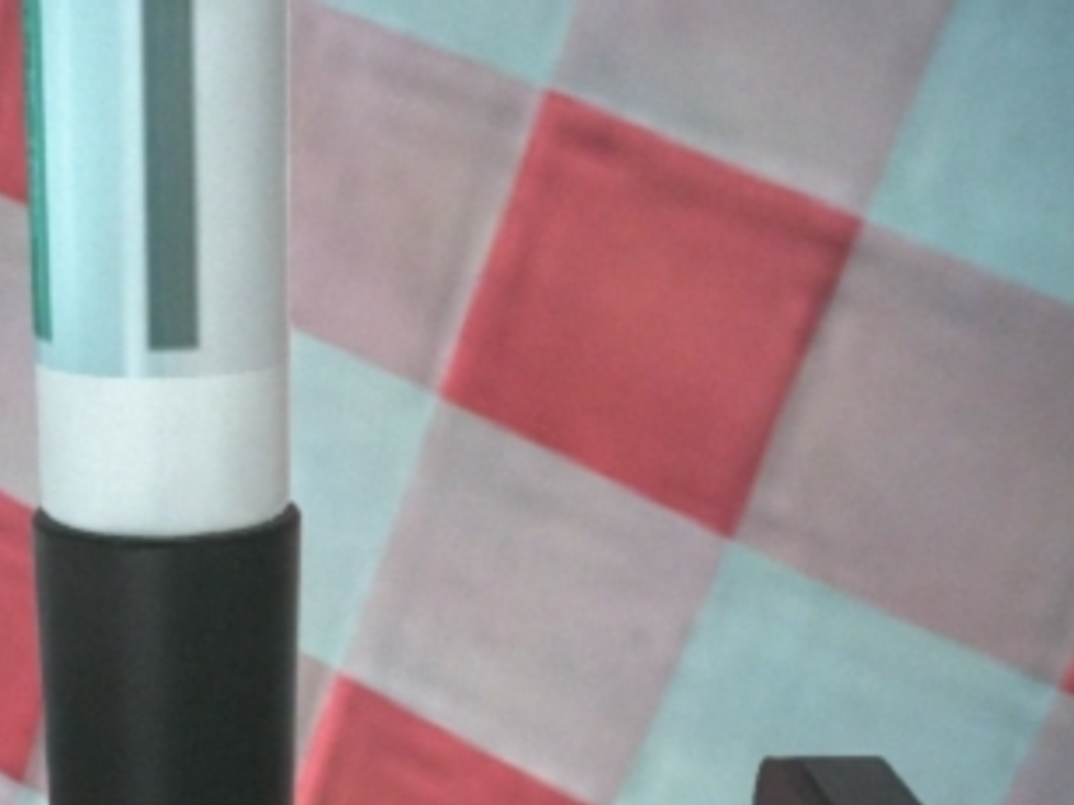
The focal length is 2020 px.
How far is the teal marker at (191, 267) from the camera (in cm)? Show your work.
True span ≈ 1.5 cm
Opposite edges: (31, 267), (289, 267)
Span in the image = 289 - 31 = 258 px
Distance = focal length * true span / span in the image = 2020 * 1.5 / 258 = 11.7 cm
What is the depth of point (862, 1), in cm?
22.3
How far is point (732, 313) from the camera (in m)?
0.24
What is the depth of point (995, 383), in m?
0.23
